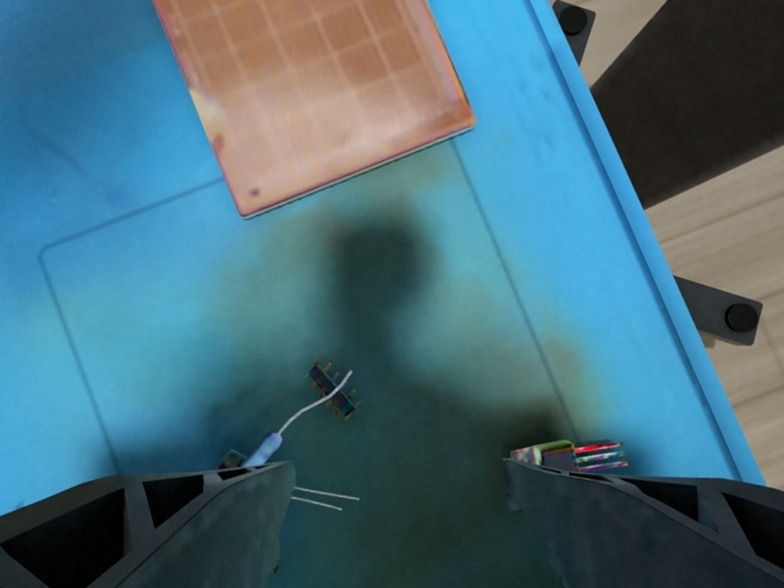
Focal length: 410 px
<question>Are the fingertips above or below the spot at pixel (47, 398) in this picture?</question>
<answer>The fingertips appear below the spot at pixel (47, 398) in the picture.</answer>
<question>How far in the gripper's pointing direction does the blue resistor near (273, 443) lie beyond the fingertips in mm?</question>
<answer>11 millimetres along the approach axis.</answer>
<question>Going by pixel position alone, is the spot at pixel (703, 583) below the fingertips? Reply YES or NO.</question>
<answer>YES.</answer>
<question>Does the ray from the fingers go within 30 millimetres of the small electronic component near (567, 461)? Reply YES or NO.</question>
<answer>NO</answer>
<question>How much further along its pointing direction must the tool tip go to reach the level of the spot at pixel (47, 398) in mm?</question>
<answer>Approximately 23 millimetres.</answer>
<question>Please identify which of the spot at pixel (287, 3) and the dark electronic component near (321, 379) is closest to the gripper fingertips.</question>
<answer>I'd say the dark electronic component near (321, 379).</answer>
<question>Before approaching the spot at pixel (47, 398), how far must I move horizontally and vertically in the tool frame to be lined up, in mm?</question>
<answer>Shift 94 millimetres to the left and 18 millimetres up.</answer>
